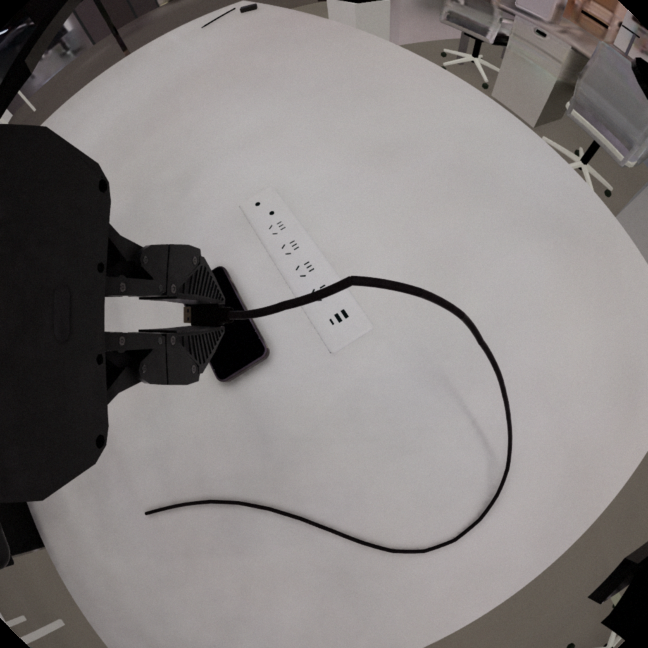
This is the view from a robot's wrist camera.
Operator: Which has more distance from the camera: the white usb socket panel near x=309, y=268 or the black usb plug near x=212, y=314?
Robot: That would be the white usb socket panel.
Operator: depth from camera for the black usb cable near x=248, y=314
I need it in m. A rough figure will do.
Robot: Maybe 0.18 m.
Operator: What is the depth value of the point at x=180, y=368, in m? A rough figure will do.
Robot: 0.14 m, roughly.
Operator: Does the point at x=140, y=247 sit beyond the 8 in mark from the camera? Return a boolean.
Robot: false
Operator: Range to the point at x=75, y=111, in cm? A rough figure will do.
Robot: I'd estimate 76 cm.
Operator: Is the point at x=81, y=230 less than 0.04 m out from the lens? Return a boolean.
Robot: false
